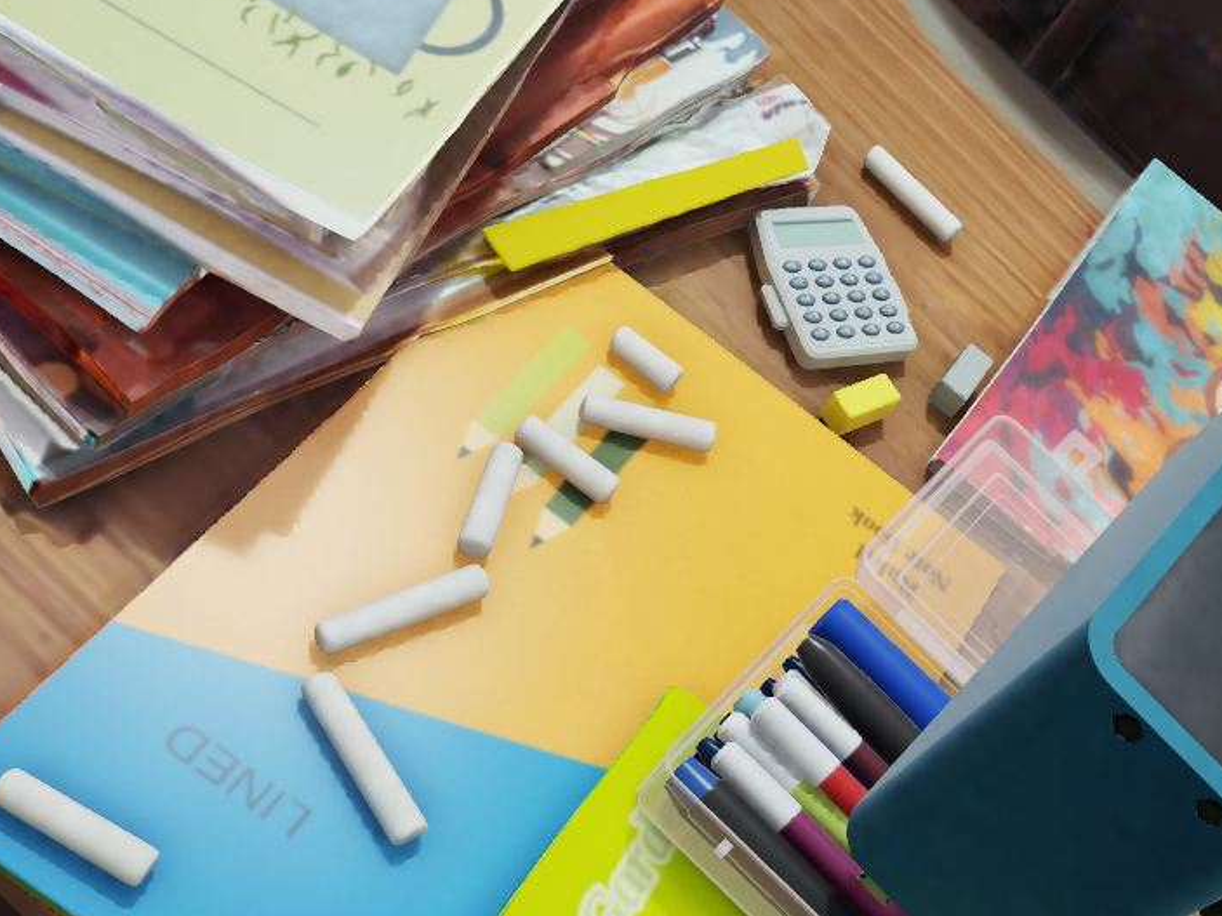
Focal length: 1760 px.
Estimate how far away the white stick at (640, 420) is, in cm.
49.0
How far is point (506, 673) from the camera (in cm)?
44.7
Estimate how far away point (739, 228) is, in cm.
56.7
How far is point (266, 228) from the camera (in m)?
0.415
